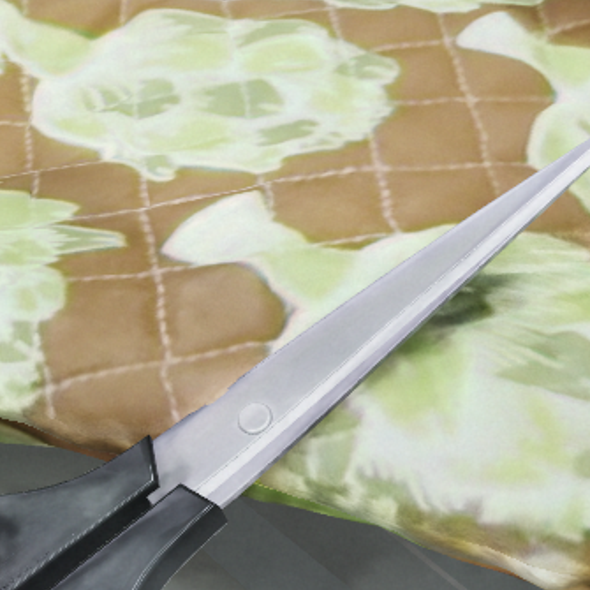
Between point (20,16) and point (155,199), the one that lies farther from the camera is point (20,16).
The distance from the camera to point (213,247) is 0.365 m.
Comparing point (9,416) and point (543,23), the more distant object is point (543,23).
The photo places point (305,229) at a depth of 0.367 m.
